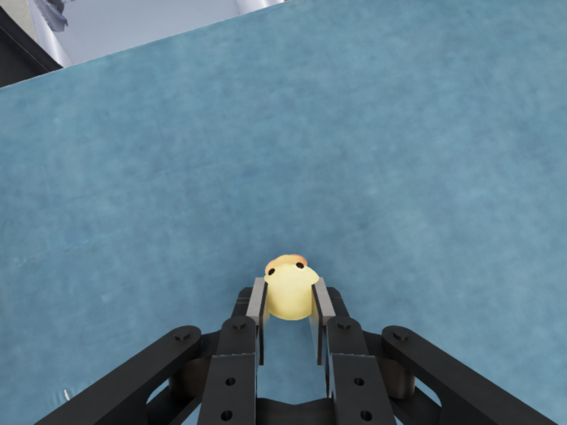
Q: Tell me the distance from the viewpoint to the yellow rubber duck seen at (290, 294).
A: 0.127 meters.
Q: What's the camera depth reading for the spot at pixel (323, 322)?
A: 0.106 meters.
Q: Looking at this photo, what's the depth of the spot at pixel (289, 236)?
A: 0.192 meters.
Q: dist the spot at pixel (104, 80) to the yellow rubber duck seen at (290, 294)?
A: 0.209 meters.
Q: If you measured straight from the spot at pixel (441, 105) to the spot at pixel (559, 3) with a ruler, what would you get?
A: 0.127 meters.
